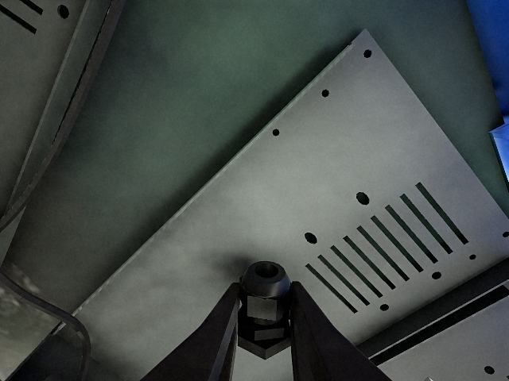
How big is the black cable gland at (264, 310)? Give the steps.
Real span: about 3.5 cm
Endpoints: (263, 358), (267, 261)
Span in the image = sqrt((267 - 263)^2 + (358 - 261)^2) = 97 px
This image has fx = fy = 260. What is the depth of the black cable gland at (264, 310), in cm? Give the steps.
Distance = focal length * real span / span in the image = 260 * 3.5 / 97 = 9.4 cm
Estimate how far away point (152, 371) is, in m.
0.056
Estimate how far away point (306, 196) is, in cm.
10.7
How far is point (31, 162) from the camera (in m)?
0.102
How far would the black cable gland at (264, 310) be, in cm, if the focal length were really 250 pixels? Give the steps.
Distance = focal length * real span / span in the image = 250 * 3.5 / 97 = 9.0 cm
